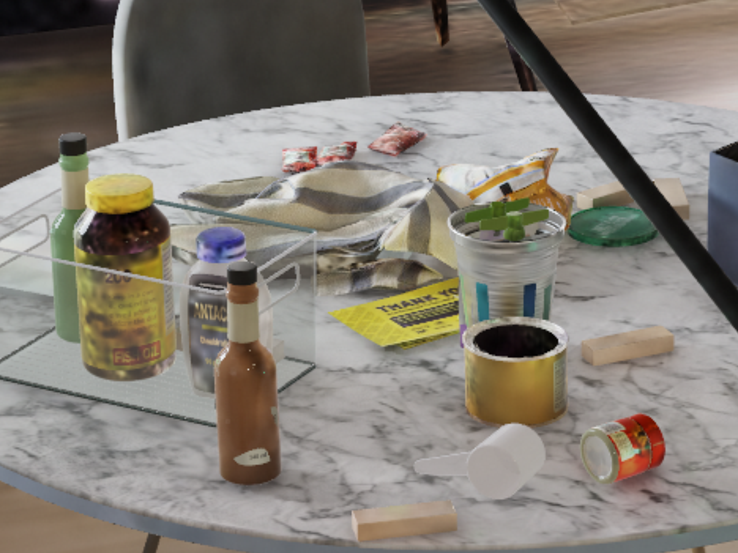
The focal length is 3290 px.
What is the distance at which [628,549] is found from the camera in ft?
8.074

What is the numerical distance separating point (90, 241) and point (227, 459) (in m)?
0.253

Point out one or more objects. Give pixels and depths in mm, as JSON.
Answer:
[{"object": "brown sauce bottle", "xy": [246, 427], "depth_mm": 2531}, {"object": "wooden block", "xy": [617, 348], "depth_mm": 2752}, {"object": "white measuring scoop", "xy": [484, 467], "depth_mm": 2514}, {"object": "open can", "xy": [519, 369], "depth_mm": 2618}, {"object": "flat yellow rectangle", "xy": [440, 308], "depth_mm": 2871}]

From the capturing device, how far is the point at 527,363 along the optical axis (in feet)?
8.586

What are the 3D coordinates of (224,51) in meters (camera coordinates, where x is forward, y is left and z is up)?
(3.826, 0.167, 0.262)

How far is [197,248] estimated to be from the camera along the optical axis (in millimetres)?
2657

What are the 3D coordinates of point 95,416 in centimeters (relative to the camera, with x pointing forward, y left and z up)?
(268.4, 22.3, -11.4)

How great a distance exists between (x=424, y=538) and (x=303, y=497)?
11.9 centimetres

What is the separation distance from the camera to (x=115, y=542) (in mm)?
4132

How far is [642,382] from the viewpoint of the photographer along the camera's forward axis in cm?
271.8

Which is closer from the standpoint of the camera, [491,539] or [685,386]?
[491,539]

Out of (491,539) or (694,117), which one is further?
(694,117)

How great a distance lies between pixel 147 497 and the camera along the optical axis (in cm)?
254.2

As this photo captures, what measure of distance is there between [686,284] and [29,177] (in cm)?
68.9

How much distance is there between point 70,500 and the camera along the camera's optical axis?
2.561 metres

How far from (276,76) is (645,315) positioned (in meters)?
1.136

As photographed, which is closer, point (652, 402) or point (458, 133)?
point (652, 402)

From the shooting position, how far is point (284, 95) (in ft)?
12.823
